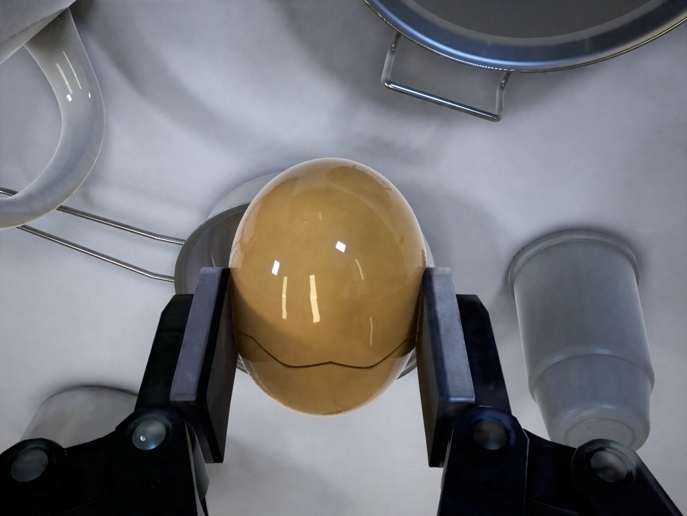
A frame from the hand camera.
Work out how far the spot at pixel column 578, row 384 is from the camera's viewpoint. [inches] 7.7
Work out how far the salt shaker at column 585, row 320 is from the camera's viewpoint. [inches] 8.2
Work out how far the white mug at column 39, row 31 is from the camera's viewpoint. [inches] 7.6
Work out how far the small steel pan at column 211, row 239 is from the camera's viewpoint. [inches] 10.3
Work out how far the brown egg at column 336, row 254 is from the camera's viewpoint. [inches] 5.0
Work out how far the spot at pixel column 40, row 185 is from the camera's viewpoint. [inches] 7.2
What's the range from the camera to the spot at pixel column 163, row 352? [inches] 5.1
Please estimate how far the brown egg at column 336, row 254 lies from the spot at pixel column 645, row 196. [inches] 5.7
